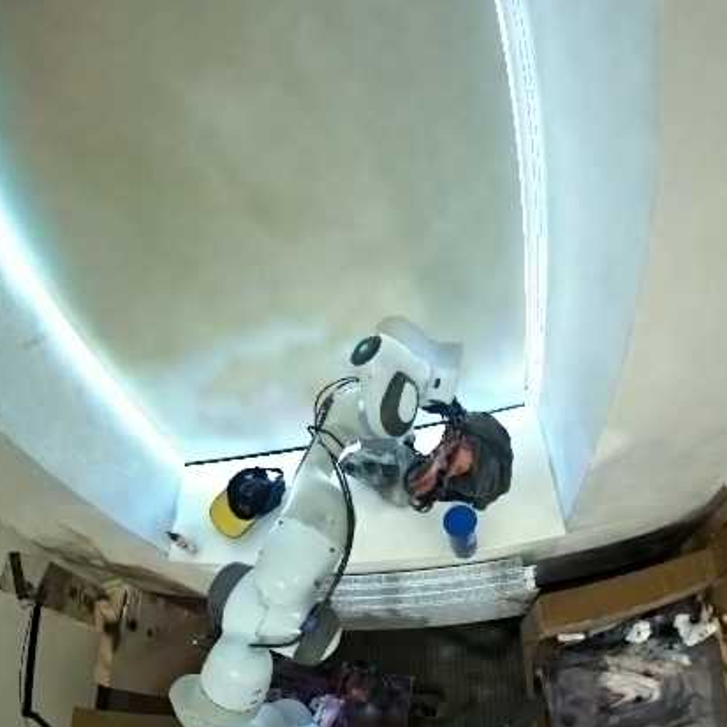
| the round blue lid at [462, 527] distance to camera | 91 centimetres |
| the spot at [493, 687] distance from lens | 134 centimetres |
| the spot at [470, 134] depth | 71 centimetres |
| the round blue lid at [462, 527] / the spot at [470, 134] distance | 82 centimetres |
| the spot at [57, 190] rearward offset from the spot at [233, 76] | 11 centimetres |
